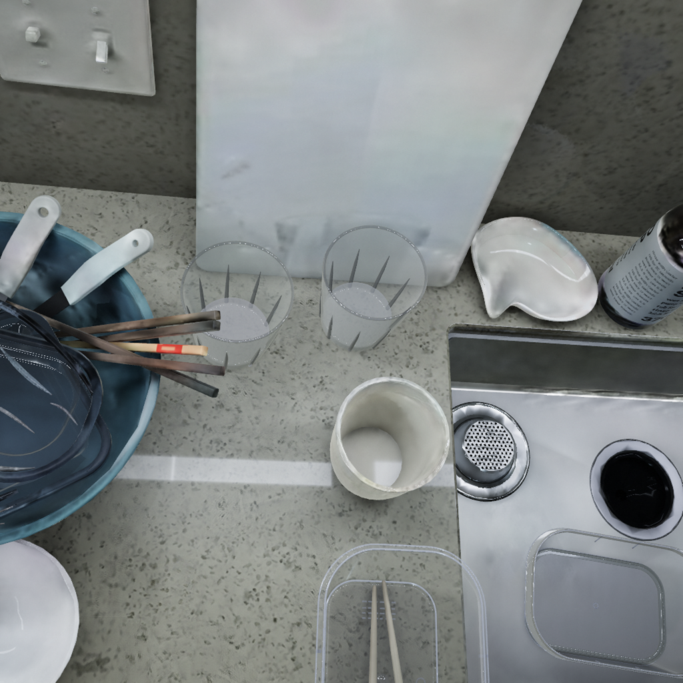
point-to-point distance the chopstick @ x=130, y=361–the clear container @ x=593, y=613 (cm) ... 56.7
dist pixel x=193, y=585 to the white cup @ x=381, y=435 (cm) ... 20.4
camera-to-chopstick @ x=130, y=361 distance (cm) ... 57.4
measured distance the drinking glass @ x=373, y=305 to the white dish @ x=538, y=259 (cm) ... 18.8
